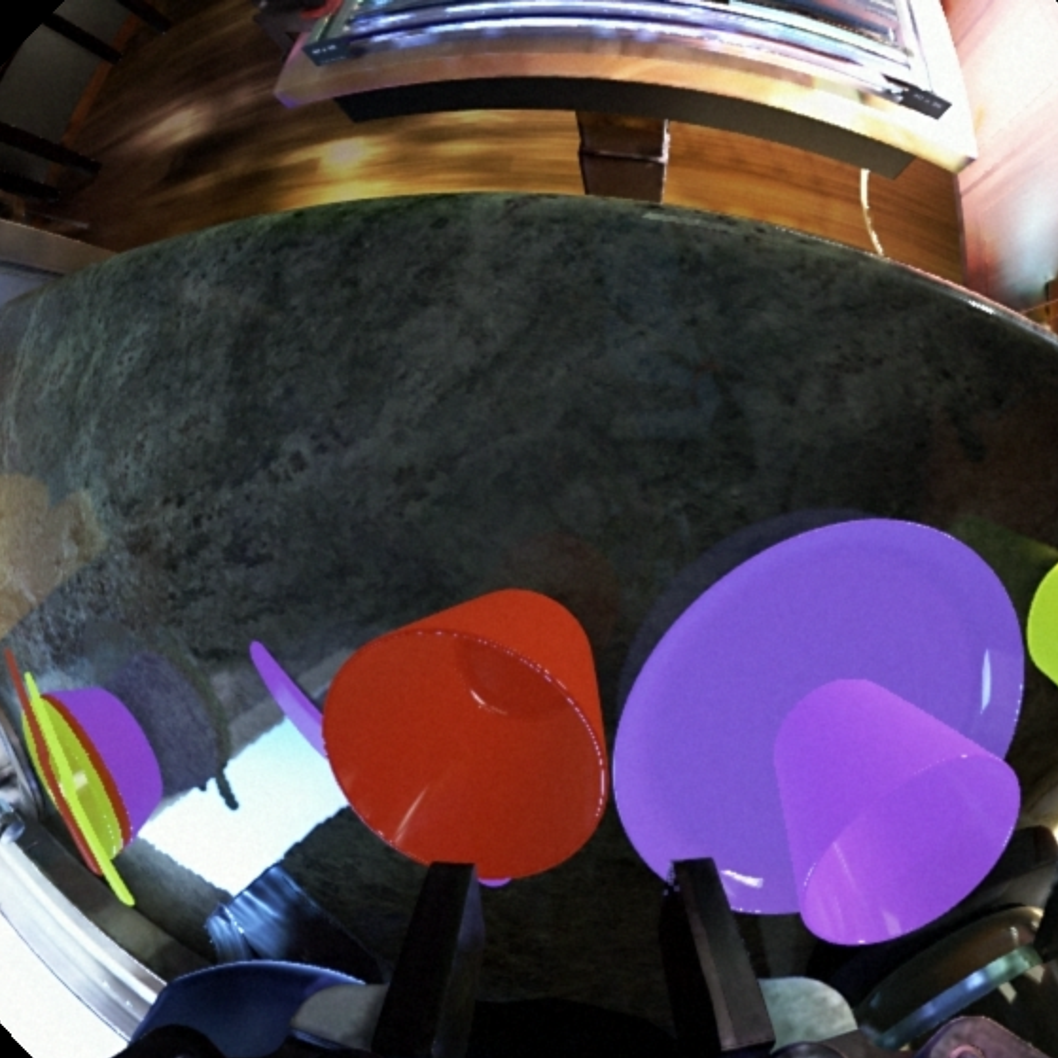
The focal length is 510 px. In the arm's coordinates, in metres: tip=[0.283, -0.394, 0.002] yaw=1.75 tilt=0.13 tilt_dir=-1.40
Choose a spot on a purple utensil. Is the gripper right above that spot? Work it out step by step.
Purple utensil: at (292, 705)
Where the gripper would land: (596, 732)
Error right in the picture: about -0.150 m
Error up in the picture: about -0.039 m, ignoring height (the point only appears above the landing spot because of the viewpoint)
Picture right, in the arm's axes = (cos(yaw), sin(yaw)) = (cos(1.75), sin(1.75)) = (-0.178, 0.984)
Picture up, in the arm's axes = (-sin(yaw), cos(yaw)) = (-0.984, -0.178)
Move = error right * picture right + error up * picture up = -0.150 * (-0.178, 0.984) + (-0.039) * (-0.984, -0.178) = (0.065, -0.141) m
New position = tip + move = (0.283, -0.394) + (0.065, -0.141) = (0.348, -0.535) m
Distance to move = sqrt(0.065^2 + (-0.141)^2) = 0.155 m
Lined up (within 0.02 m)? 0.155 >= 0.02, so no
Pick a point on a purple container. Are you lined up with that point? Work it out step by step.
Purple container: at (105, 731)
Where the gripper would land: (596, 732)
Error right in the picture: about -0.299 m
Error up in the picture: about -0.075 m
Picture right, in the arm's axes = (cos(yaw), sin(yaw)) = (cos(1.75), sin(1.75)) = (-0.178, 0.984)
Picture up, in the arm's axes = (-sin(yaw), cos(yaw)) = (-0.984, -0.178)
Move = error right * picture right + error up * picture up = -0.299 * (-0.178, 0.984) + (-0.075) * (-0.984, -0.178) = (0.127, -0.281) m
New position = tip + move = (0.283, -0.394) + (0.127, -0.281) = (0.410, -0.675) m
Distance to move = sqrt(0.127^2 + (-0.281)^2) = 0.308 m
Lined up (within 0.02 m)? 0.308 >= 0.02, so no
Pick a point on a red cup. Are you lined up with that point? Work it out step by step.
Red cup: at (426, 761)
Where the gripper would land: (596, 732)
Error right in the picture: about -0.057 m
Error up in the picture: about -0.024 m
Picture right, in the arm's axes = (cos(yaw), sin(yaw)) = (cos(1.75), sin(1.75)) = (-0.178, 0.984)
Picture up, in the arm's axes = (-sin(yaw), cos(yaw)) = (-0.984, -0.178)
Move = error right * picture right + error up * picture up = -0.057 * (-0.178, 0.984) + (-0.024) * (-0.984, -0.178) = (0.034, -0.052) m
New position = tip + move = (0.283, -0.394) + (0.034, -0.052) = (0.317, -0.446) m
Distance to move = sqrt(0.034^2 + (-0.052)^2) = 0.062 m
Lined up (within 0.02 m)? 0.062 >= 0.02, so no
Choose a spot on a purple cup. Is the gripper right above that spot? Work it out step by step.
Purple cup: at (941, 820)
Where the gripper would land: (596, 732)
Error right in the picture: about 0.130 m
Error up in the picture: about -0.048 m
Picture right, in the arm's axes = (cos(yaw), sin(yaw)) = (cos(1.75), sin(1.75)) = (-0.178, 0.984)
Picture up, in the arm's axes = (-sin(yaw), cos(yaw)) = (-0.984, -0.178)
Move = error right * picture right + error up * picture up = 0.130 * (-0.178, 0.984) + (-0.048) * (-0.984, -0.178) = (0.024, 0.136) m
New position = tip + move = (0.283, -0.394) + (0.024, 0.136) = (0.307, -0.258) m
Distance to move = sqrt(0.024^2 + 0.136^2) = 0.138 m
Lined up (within 0.02 m)? 0.138 >= 0.02, so no
